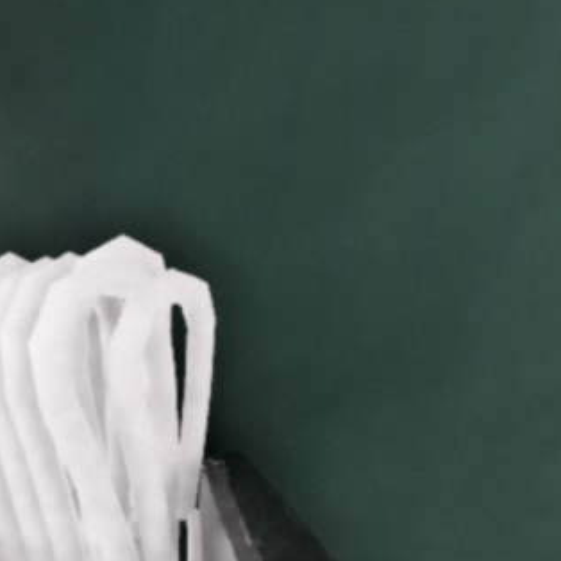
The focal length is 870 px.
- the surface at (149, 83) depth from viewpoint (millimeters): 84
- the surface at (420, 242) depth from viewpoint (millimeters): 98
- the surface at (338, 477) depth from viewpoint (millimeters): 109
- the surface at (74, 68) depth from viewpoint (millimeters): 82
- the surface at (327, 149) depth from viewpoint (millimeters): 91
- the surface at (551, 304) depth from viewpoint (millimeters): 105
